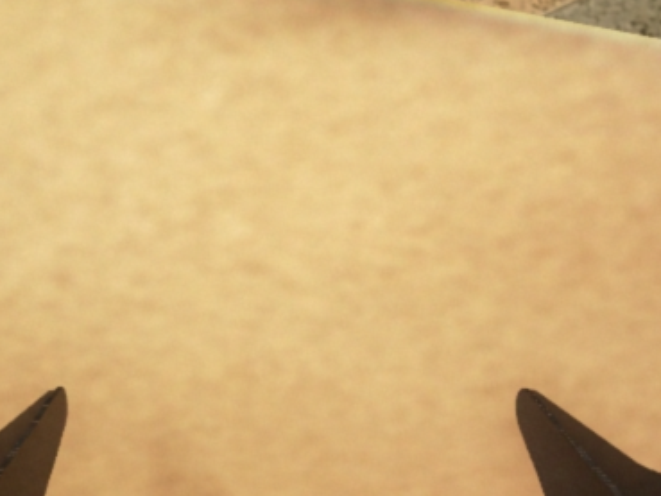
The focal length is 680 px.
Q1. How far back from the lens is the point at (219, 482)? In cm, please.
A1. 16.2

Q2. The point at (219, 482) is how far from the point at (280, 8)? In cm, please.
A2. 10.9

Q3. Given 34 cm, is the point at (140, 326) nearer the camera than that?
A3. yes

